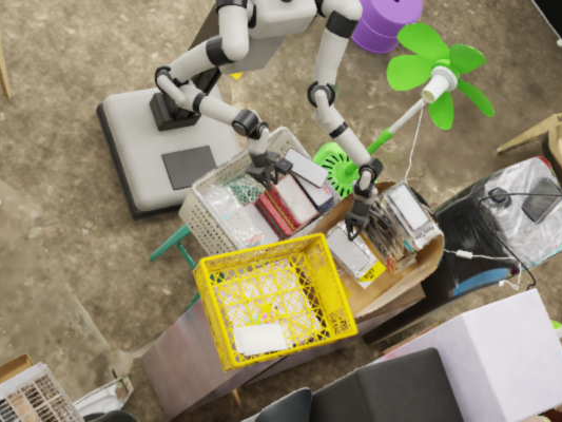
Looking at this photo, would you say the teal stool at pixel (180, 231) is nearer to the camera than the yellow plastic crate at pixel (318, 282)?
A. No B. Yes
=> A.
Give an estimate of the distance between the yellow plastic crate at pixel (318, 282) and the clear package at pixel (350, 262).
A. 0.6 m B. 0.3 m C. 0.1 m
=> B.
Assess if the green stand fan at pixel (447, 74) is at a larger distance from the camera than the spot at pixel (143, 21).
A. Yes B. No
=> B.
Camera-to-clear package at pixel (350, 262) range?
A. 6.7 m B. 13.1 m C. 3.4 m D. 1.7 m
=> C.
